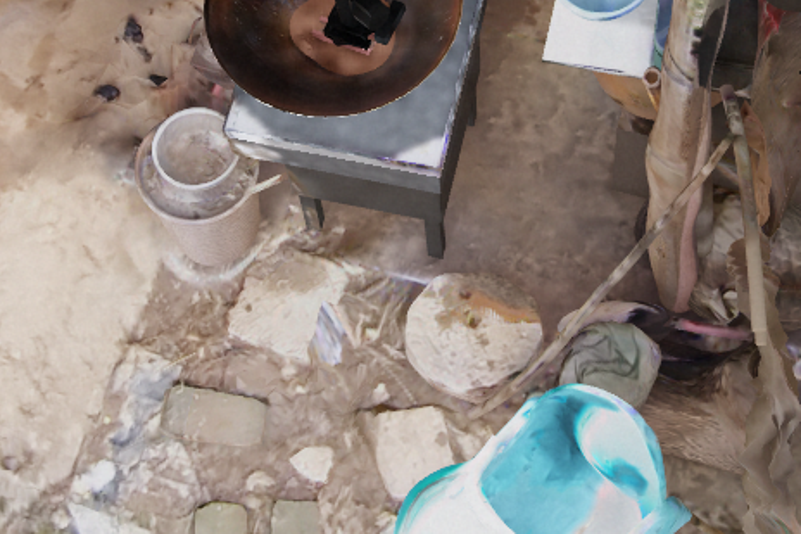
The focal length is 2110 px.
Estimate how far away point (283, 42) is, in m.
4.349
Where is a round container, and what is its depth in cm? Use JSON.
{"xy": [201, 140], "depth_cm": 469.5}
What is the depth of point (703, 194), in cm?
430.1
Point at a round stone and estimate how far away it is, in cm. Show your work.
Position in the image: (485, 343)
Edges: (425, 378), (516, 286)
Size in pixels = sqrt((516 - 425)**2 + (378 - 286)**2) = 129 px
Real size ~ 29.7 cm
Depth = focal length * real size / size in pixels = 2110 * 29.7 / 129 = 485.8 cm
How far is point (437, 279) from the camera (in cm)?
482.7
